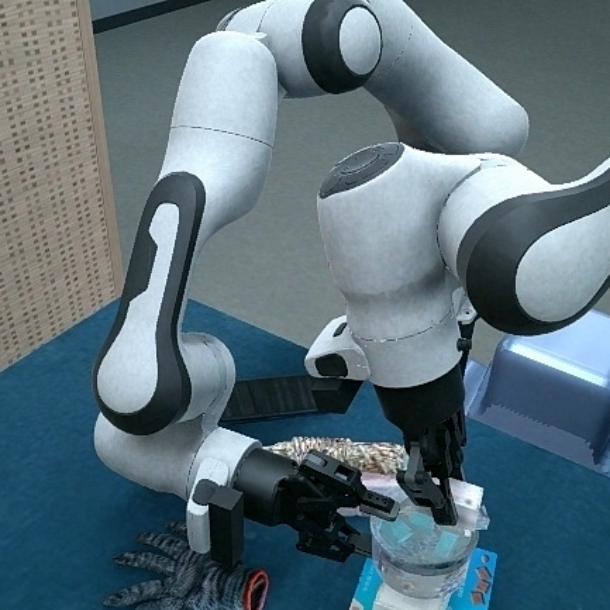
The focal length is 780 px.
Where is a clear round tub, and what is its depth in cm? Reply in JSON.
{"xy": [402, 579], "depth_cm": 75.9}
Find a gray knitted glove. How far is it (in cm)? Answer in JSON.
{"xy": [240, 589], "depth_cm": 86.0}
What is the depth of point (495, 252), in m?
0.503
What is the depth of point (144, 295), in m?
0.752
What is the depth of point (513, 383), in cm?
126.1
